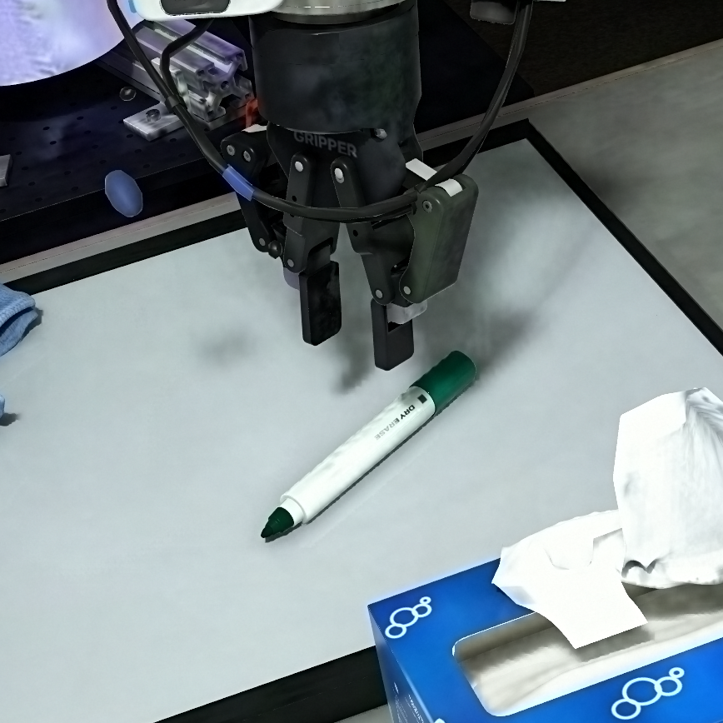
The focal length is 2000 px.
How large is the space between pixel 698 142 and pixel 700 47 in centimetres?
13.0

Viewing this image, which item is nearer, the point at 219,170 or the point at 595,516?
the point at 595,516

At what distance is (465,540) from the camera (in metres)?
0.93

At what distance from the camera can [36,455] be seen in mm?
1051

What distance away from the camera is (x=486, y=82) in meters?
1.40

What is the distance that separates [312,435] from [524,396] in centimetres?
11.0

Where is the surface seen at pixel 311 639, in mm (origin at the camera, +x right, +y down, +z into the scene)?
(-22, 125, 896)

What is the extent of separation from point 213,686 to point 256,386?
22.8cm

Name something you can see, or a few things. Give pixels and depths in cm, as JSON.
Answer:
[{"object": "white marker", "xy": [419, 405], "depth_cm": 100.5}, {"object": "white tissue", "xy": [688, 461], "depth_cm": 77.3}]

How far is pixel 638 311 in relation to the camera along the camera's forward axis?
3.494 ft

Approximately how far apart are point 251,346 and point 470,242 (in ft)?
0.48

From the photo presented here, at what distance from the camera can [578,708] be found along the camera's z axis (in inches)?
28.64

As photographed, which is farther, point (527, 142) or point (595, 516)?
point (527, 142)

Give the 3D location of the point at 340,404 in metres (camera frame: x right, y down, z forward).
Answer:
(-0.011, 0.022, 1.042)

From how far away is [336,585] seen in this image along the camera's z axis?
923 mm

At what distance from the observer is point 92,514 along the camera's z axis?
1.00m

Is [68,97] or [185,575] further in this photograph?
[68,97]

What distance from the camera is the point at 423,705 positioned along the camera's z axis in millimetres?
741
